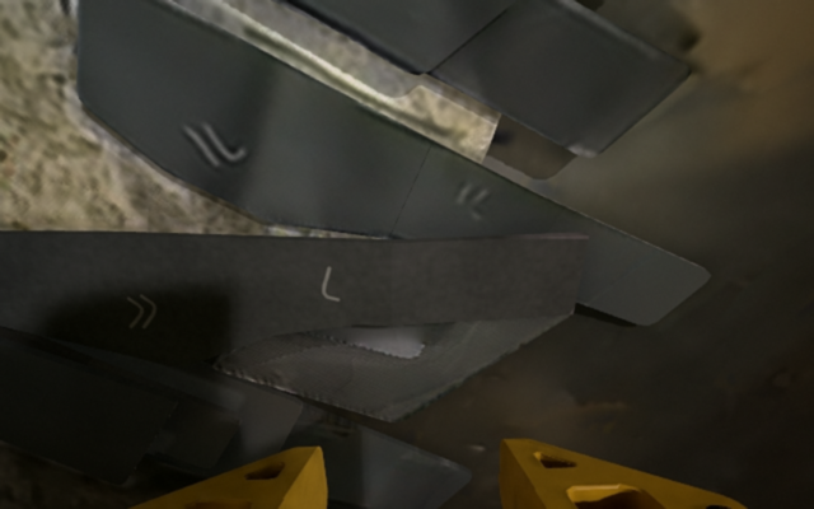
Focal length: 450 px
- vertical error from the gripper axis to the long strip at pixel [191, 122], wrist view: Up by 6.2 cm
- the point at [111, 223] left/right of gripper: Left
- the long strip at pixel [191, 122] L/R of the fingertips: Left
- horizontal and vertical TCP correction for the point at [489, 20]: Right by 1.8 cm, up by 8.5 cm
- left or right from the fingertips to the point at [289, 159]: Left
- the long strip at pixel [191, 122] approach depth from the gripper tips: 4.7 cm
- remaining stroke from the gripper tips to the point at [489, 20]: 4.4 cm
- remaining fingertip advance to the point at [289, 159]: 4.8 cm
